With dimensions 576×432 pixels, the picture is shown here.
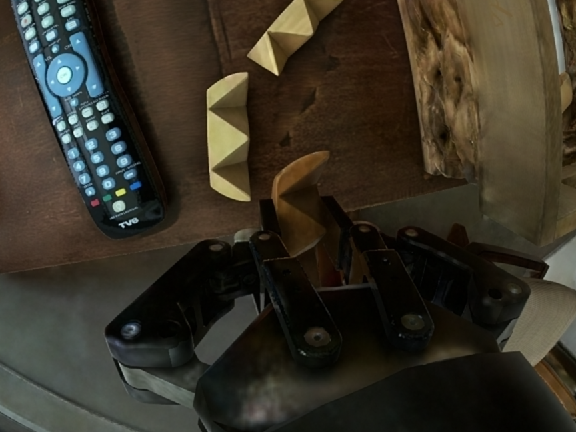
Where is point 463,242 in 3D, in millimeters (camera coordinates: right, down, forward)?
(513, 79, 903)

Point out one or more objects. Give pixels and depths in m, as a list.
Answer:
- long remote (64,1): 0.134 m

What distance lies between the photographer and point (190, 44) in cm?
18.2

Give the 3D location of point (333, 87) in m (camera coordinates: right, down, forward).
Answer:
(0.031, -0.082, 0.207)

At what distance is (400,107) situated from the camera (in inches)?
8.63

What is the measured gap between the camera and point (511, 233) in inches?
40.74

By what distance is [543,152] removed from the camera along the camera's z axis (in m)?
0.114

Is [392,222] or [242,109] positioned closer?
[242,109]

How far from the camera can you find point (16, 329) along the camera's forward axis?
7.83 inches

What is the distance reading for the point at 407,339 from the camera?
0.075m

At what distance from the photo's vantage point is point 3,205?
0.192 metres

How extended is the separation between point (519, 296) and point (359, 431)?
0.084m

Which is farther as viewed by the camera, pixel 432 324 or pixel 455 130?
pixel 455 130

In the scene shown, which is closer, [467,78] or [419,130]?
[467,78]

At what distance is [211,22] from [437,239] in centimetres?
17.3

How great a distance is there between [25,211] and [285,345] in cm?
22.7

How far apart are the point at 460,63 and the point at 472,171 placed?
0.196 ft

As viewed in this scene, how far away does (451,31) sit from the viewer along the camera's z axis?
0.475ft
